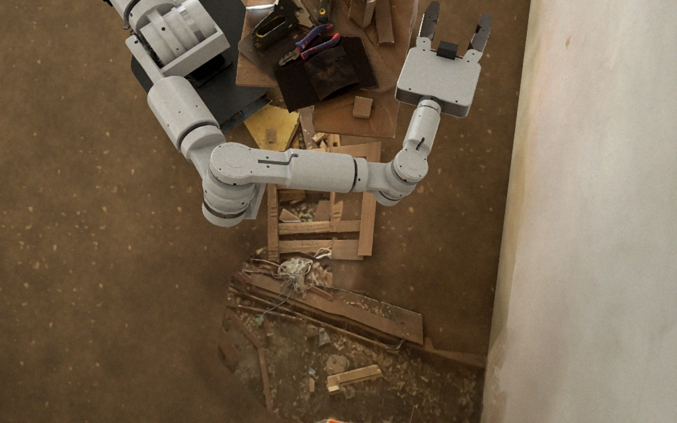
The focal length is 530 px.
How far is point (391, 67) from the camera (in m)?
1.368
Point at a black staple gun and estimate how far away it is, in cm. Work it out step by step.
Position in the image: (279, 14)
Opposite edges: (251, 32), (306, 10)
Span in the image = √((306 − 251)² + (32 − 10)²) = 59 px
Actual span ≈ 15.2 cm
Distance = focal length × actual span / span in the image = 530 × 15.2 / 59 = 136.5 cm
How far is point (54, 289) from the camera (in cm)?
230.9
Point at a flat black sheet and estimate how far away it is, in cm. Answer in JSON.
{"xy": [291, 87], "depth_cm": 135.5}
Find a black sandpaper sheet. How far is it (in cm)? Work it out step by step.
Position in the image: (324, 78)
Opposite edges: (310, 81), (349, 62)
Span in the image = √((349 − 310)² + (81 − 62)²) = 43 px
Actual span ≈ 11.0 cm
Distance = focal length × actual span / span in the image = 530 × 11.0 / 43 = 135.6 cm
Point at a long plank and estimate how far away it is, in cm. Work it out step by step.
Position in the image: (353, 309)
Opposite edges: (302, 288), (422, 330)
Span in the image = √((422 − 302)² + (330 − 288)²) = 127 px
Actual span ≈ 52.7 cm
Distance = focal length × actual span / span in the image = 530 × 52.7 / 127 = 219.9 cm
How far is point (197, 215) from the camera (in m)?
2.305
